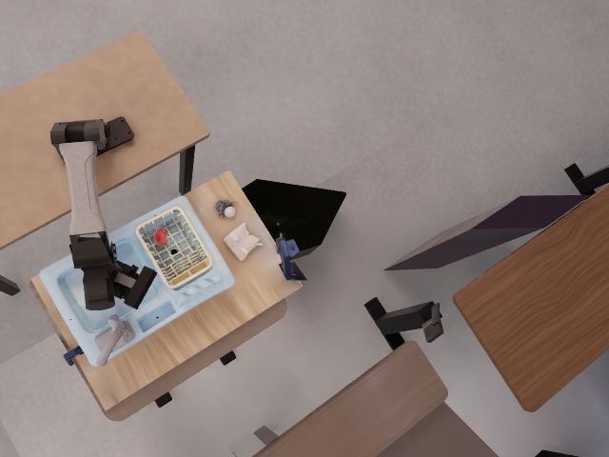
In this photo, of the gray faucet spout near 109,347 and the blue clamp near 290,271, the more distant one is the blue clamp.
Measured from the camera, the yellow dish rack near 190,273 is 1.4 m away.
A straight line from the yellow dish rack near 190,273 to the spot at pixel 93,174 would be 0.4 m long.
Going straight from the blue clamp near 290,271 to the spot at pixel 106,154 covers 0.6 m.
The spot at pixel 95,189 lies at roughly 1.1 m from the camera.
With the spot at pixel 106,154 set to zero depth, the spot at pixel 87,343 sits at -0.2 m.
